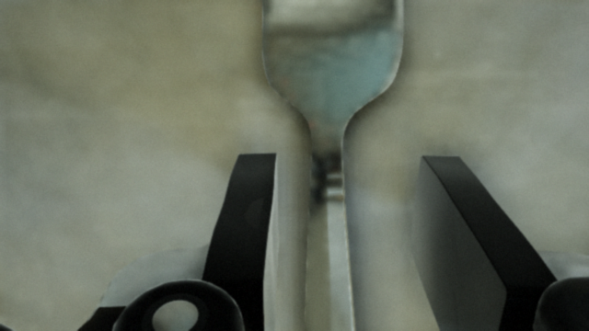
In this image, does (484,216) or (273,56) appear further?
(273,56)

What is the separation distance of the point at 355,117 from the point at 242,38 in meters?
0.03

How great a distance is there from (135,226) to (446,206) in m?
0.08

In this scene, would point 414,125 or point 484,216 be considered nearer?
point 484,216

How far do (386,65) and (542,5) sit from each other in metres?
0.03

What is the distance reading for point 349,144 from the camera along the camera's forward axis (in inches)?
3.99

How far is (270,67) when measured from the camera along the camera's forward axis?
9.5cm

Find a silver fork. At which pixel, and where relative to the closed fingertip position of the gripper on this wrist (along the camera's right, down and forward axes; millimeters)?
(312, 64), offset (-6, -27, 5)

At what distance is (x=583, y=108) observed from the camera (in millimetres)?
91

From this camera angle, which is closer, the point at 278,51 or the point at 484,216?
the point at 484,216

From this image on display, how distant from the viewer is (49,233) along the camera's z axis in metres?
0.12

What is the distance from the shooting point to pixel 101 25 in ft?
0.34

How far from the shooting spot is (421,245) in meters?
0.08

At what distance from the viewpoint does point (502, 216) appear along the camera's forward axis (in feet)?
0.21

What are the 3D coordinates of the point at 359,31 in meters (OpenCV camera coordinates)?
(0.013, -0.027, 0.092)

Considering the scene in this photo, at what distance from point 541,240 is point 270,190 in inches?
2.59

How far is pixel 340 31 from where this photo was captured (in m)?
0.09

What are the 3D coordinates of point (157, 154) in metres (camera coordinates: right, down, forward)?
(-0.033, -0.003, 0.111)
